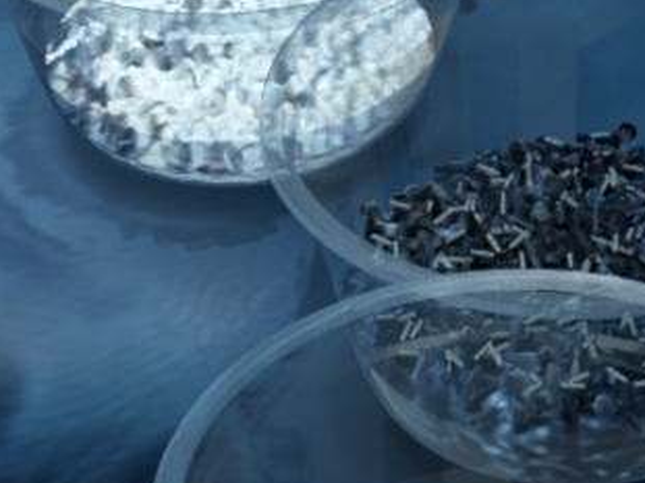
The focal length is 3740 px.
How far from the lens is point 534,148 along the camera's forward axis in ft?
2.83

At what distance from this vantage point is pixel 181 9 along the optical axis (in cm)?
93.5

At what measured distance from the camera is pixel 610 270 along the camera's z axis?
827 millimetres

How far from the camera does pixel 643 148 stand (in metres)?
0.87

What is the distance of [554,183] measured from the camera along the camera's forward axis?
84.6 cm
